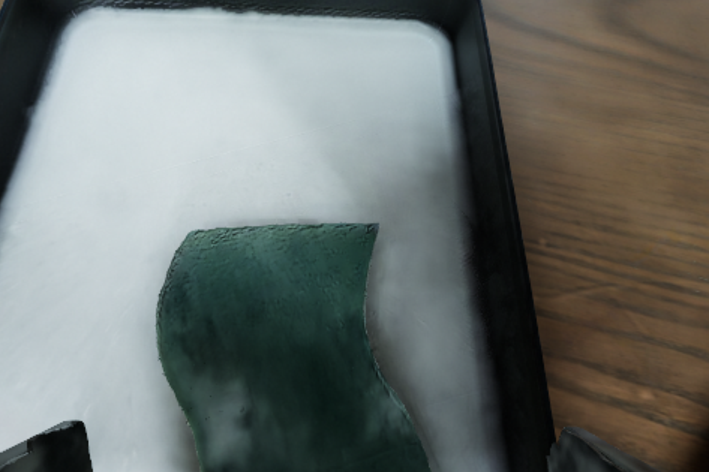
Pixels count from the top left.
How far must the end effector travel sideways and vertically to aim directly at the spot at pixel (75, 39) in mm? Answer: 111 mm left, 83 mm up.
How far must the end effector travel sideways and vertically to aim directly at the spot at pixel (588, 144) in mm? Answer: 119 mm right, 39 mm up.
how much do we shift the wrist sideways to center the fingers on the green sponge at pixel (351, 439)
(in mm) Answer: 6 mm right.
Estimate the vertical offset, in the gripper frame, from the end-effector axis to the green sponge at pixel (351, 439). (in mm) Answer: 25 mm down.
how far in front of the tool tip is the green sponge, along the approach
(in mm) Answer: 29 mm.
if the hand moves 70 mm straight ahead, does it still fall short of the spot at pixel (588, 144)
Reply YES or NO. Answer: YES.
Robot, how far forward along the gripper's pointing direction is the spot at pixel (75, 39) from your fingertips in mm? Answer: 149 mm.
